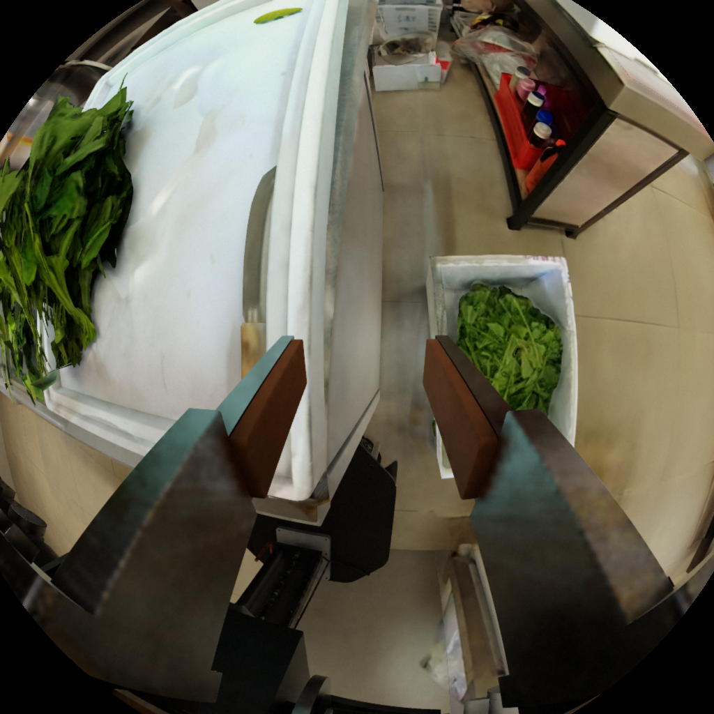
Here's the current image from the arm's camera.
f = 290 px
- how far in front of the tool tip is the spot at pixel (332, 199), along the approach
Round it. Answer in a sentence.
- The approach depth from the fingertips to the spot at pixel (332, 199) is about 13 centimeters.
- Would you say the spot at pixel (231, 388) is left or right of the gripper? Answer in a sentence.
- Relative to the gripper, the spot at pixel (231, 388) is on the left.
- In this picture, the spot at pixel (293, 302) is left of the gripper or right? Answer in a sentence.
- To grasp the spot at pixel (293, 302), the jaws have to slide left.
